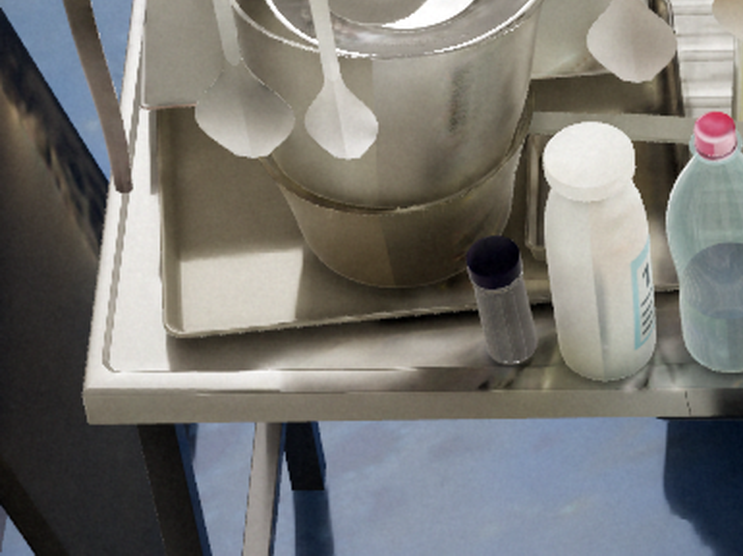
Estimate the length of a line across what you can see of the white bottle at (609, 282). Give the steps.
True size ≈ 7.6 cm
Opposite edges: (550, 288), (651, 278)
Size in the image = √((651 − 550)² + (288 − 278)²) = 101 px
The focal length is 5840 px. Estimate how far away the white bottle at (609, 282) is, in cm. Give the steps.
Depth = focal length × true size ÷ size in the image = 5840 × 7.6 ÷ 101 = 439.4 cm
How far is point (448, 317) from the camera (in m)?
4.469
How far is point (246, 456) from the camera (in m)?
5.373
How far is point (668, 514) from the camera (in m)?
5.300
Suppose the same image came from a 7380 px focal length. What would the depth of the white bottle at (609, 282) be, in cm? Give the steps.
Depth = focal length × true size ÷ size in the image = 7380 × 7.6 ÷ 101 = 555.3 cm
